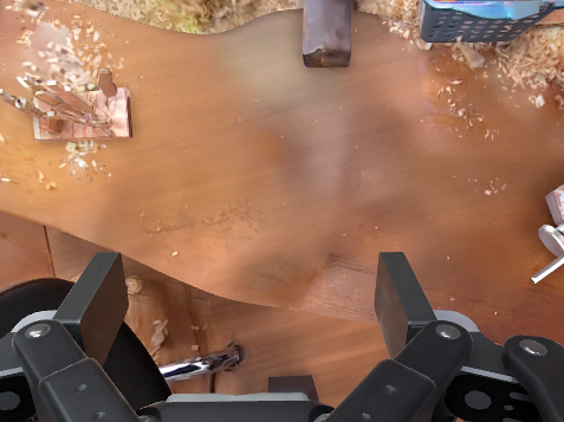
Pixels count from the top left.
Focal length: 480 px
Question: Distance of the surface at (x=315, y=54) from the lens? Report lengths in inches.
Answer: 21.2 in

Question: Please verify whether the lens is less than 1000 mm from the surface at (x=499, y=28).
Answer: yes

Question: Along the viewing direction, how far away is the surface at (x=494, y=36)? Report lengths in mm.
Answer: 538 mm

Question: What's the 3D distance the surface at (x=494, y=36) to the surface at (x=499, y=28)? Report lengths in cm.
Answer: 2.4 cm

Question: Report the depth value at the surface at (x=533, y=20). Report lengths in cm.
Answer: 48.7 cm

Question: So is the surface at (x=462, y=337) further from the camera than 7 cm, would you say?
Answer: yes

